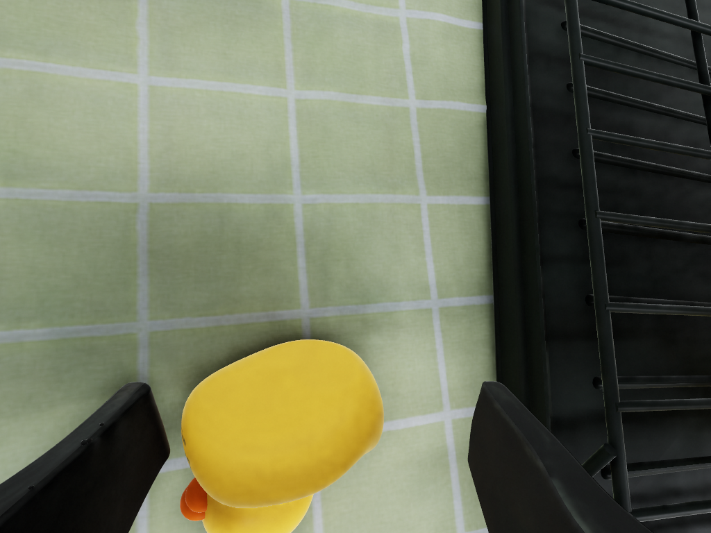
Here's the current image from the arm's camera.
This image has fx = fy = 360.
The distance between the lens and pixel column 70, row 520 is 0.058 m.
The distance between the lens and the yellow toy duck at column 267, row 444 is 0.069 m.
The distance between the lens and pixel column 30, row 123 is 0.103 m.
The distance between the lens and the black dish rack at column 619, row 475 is 0.097 m.
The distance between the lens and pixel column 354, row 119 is 0.133 m.
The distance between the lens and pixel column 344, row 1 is 0.140 m.
